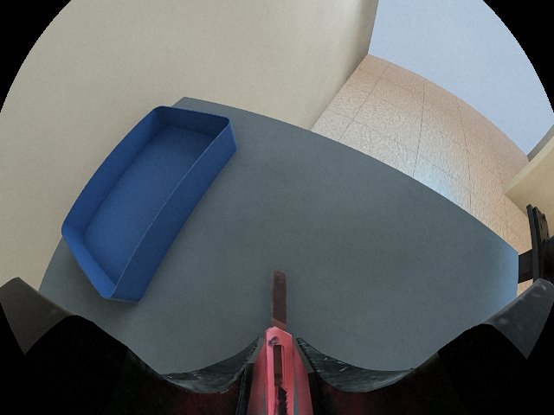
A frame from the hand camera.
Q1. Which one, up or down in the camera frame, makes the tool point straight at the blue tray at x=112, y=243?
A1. up

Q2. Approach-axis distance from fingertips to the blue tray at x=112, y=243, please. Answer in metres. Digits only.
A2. 0.072

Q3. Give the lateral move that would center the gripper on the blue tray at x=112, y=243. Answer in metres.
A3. left 0.176

